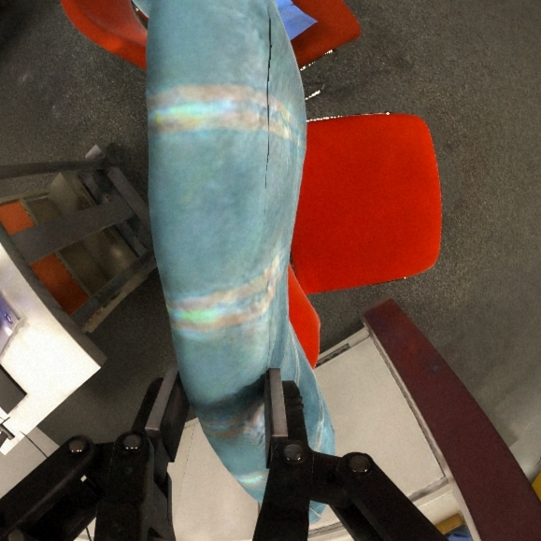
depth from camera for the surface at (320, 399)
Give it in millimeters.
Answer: Approx. 238mm
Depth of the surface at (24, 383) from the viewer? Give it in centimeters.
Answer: Approx. 43.9cm
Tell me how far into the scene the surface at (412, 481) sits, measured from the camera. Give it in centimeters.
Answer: Approx. 51.5cm
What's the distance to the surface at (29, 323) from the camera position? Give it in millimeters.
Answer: Approx. 378mm
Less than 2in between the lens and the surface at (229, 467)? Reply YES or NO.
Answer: NO
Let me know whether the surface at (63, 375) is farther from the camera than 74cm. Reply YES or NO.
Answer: NO
